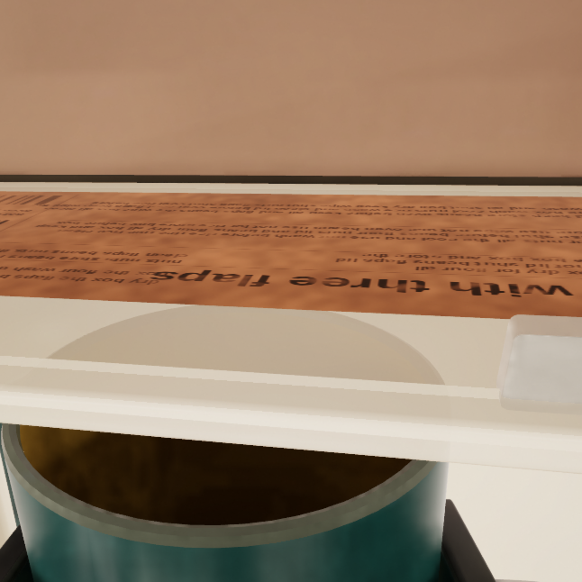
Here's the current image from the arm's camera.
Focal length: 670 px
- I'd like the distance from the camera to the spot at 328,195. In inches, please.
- 5.3 inches
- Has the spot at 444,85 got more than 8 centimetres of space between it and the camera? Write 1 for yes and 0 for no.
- 1
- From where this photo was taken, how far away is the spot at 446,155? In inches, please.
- 5.8 inches
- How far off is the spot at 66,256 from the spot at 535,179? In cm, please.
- 9.8 centimetres
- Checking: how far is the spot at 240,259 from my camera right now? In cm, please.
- 9.7 centimetres
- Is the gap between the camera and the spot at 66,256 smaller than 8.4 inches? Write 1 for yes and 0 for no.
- 1
